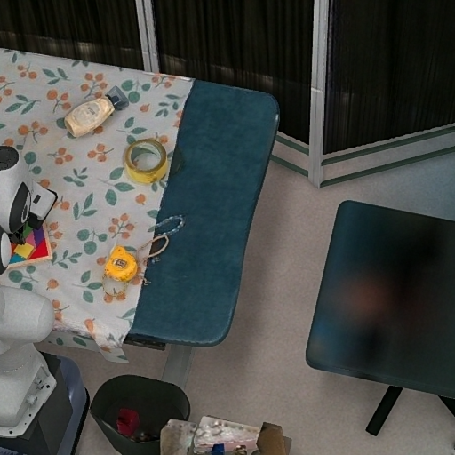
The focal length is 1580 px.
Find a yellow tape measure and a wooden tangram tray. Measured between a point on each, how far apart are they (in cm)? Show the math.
Yellow tape measure: at (124, 262), depth: about 365.5 cm
Wooden tangram tray: at (23, 263), depth: about 370.6 cm
Gap in the image plane: about 24.1 cm
Depth gap = 370.6 - 365.5 = 5.1 cm
Straight-line distance = sqrt(gap in the image plane^2 + depth gap^2) = sqrt(24.1^2 + 5.1^2) = 24.6 cm
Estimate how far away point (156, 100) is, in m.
3.92
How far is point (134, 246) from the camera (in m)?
3.73
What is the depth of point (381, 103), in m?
4.32
